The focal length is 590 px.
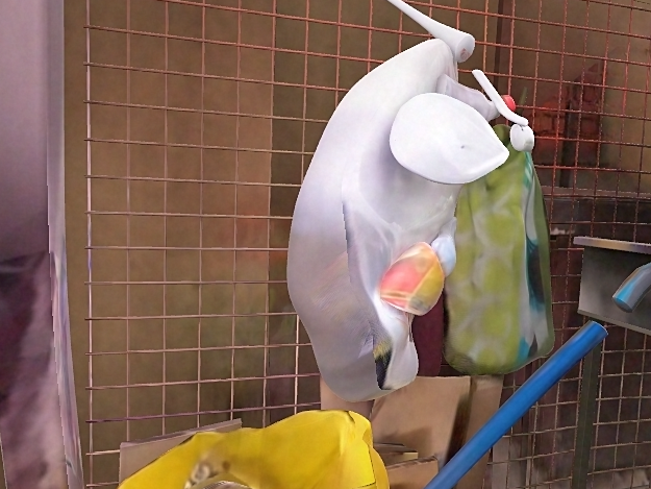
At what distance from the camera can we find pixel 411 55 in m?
0.816

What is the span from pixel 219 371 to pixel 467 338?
0.753 m

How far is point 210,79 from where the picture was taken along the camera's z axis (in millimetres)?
1499

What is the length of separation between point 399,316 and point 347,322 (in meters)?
0.069

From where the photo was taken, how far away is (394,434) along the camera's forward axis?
101.3 centimetres

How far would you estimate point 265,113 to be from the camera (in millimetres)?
1550

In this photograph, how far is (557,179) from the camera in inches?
68.65

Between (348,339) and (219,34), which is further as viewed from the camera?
(219,34)

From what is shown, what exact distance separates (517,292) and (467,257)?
0.118 meters

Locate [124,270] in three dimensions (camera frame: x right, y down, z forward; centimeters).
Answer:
(-47.5, 6.3, 146.7)

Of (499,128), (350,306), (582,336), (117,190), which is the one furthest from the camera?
(117,190)

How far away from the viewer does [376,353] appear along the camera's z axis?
77.9cm

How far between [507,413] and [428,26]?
652 millimetres

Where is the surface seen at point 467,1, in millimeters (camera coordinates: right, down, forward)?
(397, -676, 1630)

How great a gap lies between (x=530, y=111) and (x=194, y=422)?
1.272m

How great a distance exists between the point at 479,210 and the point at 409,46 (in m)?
0.752

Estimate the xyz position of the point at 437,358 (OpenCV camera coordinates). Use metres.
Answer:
(0.204, 0.205, 1.050)

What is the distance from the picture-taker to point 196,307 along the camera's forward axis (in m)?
1.531

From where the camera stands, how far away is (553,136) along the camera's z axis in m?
1.722

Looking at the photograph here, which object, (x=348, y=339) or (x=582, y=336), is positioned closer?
(x=582, y=336)

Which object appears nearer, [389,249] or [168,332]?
[389,249]

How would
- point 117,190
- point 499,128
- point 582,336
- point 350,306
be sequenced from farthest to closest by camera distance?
1. point 117,190
2. point 499,128
3. point 350,306
4. point 582,336

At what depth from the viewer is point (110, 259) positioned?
145.5 cm
